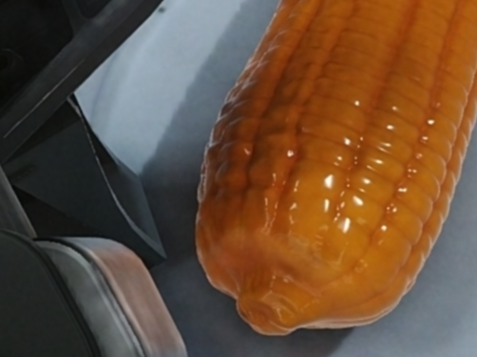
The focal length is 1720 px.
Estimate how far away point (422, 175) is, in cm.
31.6
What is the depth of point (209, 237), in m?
0.32
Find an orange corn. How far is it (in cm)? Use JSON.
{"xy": [348, 93], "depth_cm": 31.7}
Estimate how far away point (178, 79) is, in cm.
37.2
